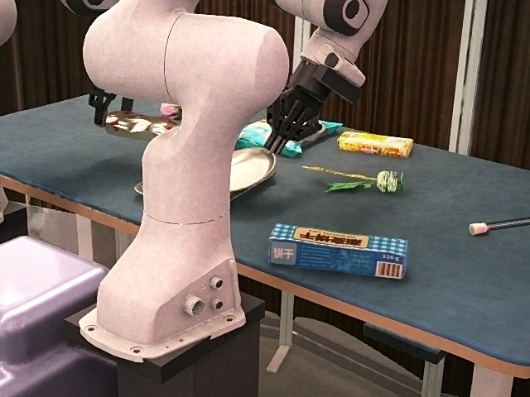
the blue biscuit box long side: 0.21 m
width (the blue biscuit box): 0.06 m
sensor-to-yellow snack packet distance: 1.80 m
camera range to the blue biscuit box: 1.26 m
